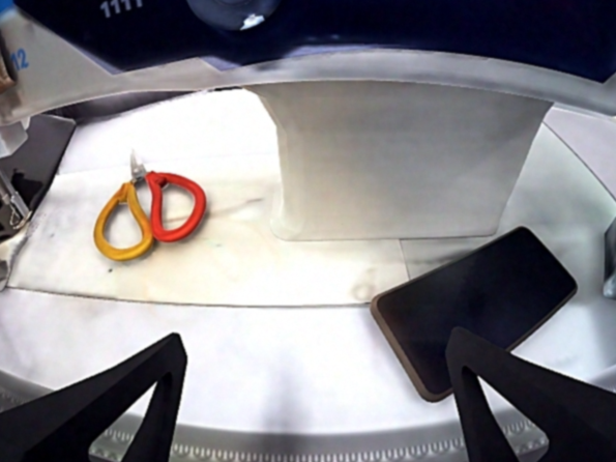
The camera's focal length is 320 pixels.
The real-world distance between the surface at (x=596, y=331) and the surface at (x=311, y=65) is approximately 26.6 cm.
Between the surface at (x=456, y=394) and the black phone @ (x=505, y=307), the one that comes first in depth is the surface at (x=456, y=394).
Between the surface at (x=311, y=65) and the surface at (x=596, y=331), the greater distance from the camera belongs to the surface at (x=596, y=331).
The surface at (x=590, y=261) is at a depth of 20.8 cm.
